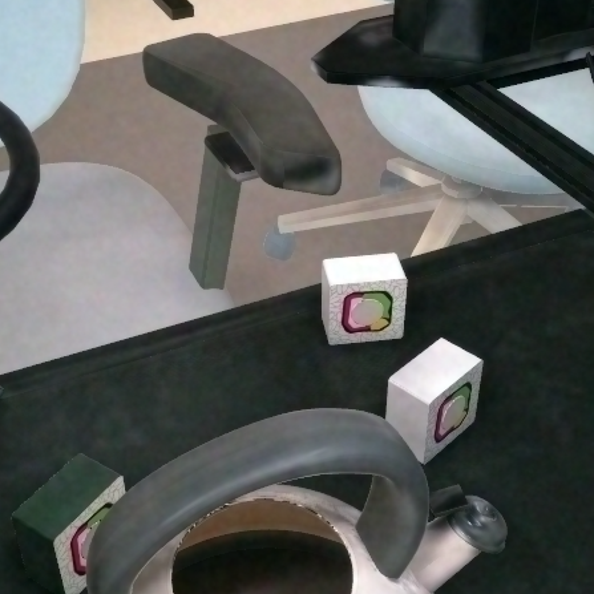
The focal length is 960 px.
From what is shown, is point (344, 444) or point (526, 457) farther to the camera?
point (526, 457)

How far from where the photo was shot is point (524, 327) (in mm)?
479

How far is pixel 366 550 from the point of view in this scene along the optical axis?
293 mm

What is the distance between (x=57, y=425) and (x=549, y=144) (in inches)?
13.49

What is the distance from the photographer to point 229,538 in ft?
1.196

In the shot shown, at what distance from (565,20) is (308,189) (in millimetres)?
236

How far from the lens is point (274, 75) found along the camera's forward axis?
895 millimetres

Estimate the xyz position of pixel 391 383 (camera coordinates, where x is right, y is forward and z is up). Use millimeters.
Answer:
(39, 395, -35)

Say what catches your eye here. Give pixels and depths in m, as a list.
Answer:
- white block (355, 303): 0.454 m

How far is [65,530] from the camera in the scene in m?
0.334

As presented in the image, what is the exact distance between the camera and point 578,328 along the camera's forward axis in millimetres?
478

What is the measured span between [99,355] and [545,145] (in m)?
0.302

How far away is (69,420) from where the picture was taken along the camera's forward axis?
1.403 feet

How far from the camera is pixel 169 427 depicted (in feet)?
1.393

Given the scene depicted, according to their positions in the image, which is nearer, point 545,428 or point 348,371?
point 545,428

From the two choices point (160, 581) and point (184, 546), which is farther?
point (184, 546)

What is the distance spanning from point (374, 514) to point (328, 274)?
0.179m

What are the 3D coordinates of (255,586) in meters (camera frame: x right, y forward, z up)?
(-0.015, 0.356, -0.107)
